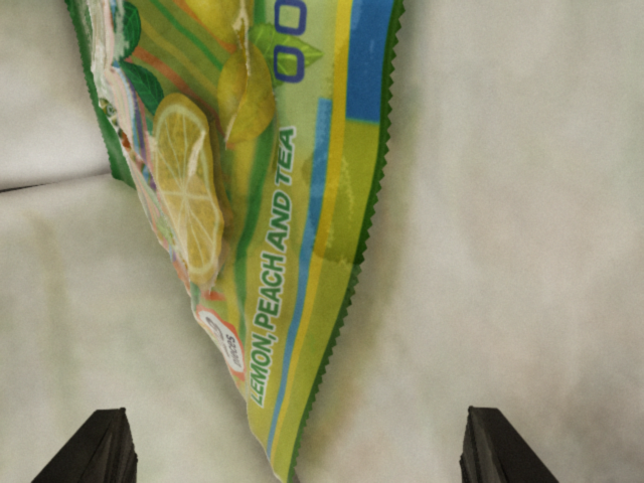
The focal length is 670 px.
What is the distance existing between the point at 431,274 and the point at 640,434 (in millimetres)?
47

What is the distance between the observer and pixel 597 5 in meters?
0.07

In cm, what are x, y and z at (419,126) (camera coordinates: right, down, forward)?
(1.7, -2.0, 11.5)

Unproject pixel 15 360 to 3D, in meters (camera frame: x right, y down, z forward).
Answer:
(-0.080, 0.031, 0.175)

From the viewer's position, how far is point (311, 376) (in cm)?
13.9

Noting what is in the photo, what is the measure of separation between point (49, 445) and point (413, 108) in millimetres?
115

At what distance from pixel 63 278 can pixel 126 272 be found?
18 millimetres

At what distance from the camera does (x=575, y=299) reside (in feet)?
0.30

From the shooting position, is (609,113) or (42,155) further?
(42,155)

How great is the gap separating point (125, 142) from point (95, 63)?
2.1cm

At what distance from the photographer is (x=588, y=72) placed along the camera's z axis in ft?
0.26

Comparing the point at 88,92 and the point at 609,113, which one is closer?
the point at 609,113

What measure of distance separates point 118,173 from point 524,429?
195 millimetres

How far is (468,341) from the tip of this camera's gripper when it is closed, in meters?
0.03

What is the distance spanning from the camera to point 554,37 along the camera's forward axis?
81 millimetres

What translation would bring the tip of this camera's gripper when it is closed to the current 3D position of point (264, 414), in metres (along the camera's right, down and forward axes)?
(-0.010, 0.013, 0.055)

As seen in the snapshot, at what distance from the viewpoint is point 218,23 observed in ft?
0.40

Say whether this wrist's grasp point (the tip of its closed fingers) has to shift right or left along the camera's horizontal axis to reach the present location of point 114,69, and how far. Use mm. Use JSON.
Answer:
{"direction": "left", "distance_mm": 44}

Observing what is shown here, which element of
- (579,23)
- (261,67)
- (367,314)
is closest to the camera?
(579,23)

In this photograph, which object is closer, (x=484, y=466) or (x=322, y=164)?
(x=484, y=466)

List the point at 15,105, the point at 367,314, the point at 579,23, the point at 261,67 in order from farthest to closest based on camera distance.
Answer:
1. the point at 15,105
2. the point at 367,314
3. the point at 261,67
4. the point at 579,23

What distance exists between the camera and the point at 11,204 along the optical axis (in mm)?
242

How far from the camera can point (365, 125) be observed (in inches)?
4.41

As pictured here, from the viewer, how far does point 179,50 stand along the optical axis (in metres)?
0.13

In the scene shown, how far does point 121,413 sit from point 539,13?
0.08 metres

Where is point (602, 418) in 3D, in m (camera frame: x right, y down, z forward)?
(0.039, 0.024, 0.092)

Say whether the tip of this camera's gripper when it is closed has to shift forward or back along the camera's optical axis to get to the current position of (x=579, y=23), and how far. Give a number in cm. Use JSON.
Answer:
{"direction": "back", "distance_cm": 2.6}
